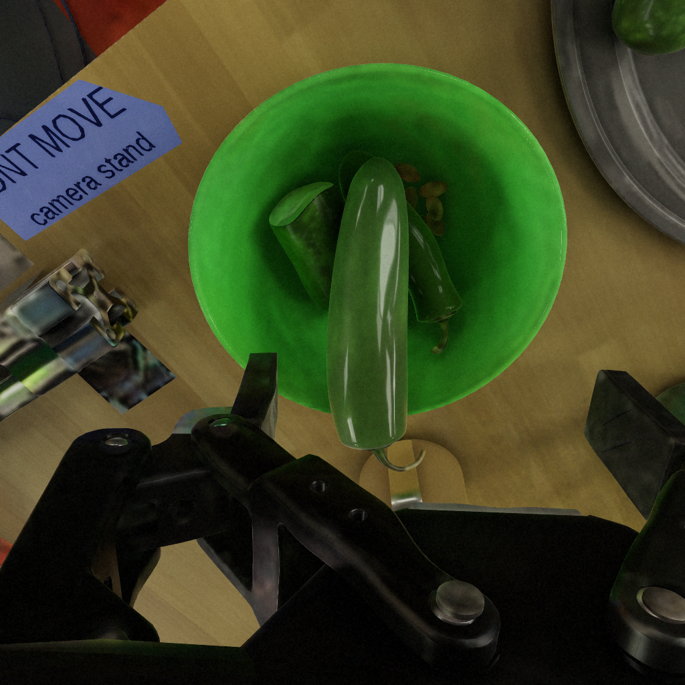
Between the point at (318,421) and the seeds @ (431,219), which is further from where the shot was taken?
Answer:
the point at (318,421)
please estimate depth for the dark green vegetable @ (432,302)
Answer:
27.5cm
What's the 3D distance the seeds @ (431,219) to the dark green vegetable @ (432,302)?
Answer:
4.9cm
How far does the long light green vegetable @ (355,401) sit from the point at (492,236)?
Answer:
10.7cm
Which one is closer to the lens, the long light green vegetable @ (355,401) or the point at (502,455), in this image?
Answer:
the long light green vegetable @ (355,401)
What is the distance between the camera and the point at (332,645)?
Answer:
7.0cm
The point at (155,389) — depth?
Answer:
35.8cm
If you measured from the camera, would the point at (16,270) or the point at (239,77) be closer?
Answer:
the point at (239,77)
